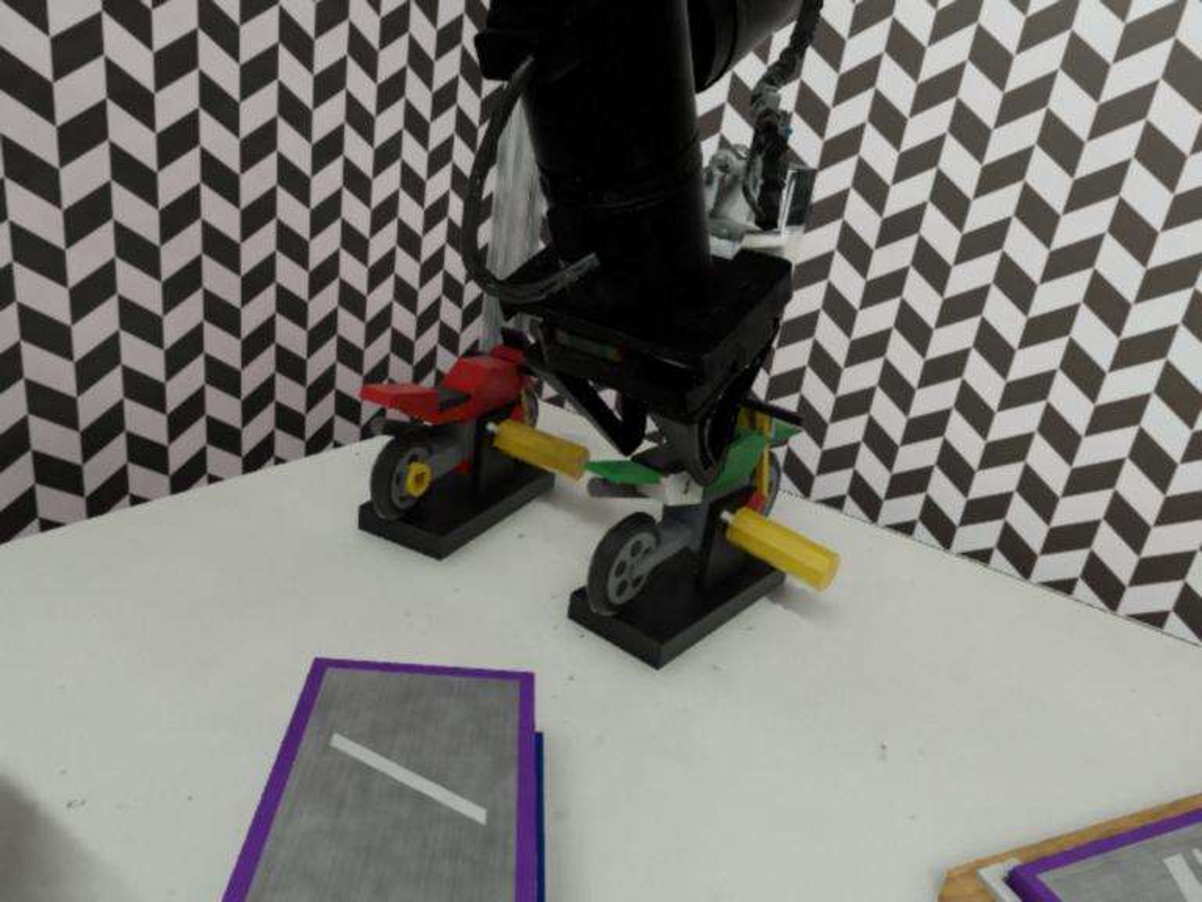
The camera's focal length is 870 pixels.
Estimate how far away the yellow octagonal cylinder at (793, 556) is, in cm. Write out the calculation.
True size ≈ 5.5 cm
Endpoints: (737, 510), (829, 585)
Size in pixels = √((829 - 737)² + (585 - 510)²) = 119 px
Depth = focal length × true size / size in pixels = 870 × 5.5 / 119 = 40.2 cm
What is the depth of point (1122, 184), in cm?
48.2
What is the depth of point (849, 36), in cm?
54.5
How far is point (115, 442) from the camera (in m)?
0.504
